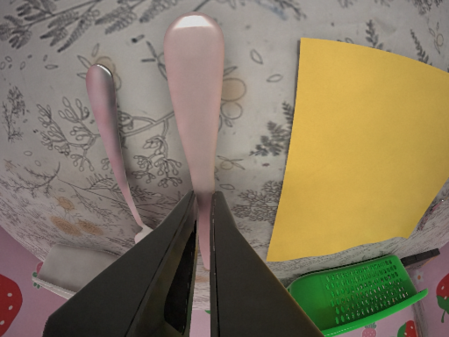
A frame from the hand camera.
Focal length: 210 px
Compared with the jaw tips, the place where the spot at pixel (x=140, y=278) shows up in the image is lower.
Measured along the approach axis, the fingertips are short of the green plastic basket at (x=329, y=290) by 1 cm.
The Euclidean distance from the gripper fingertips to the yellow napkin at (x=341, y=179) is 9 cm.
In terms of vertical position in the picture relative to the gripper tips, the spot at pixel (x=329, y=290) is further down.
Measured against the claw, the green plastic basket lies right.
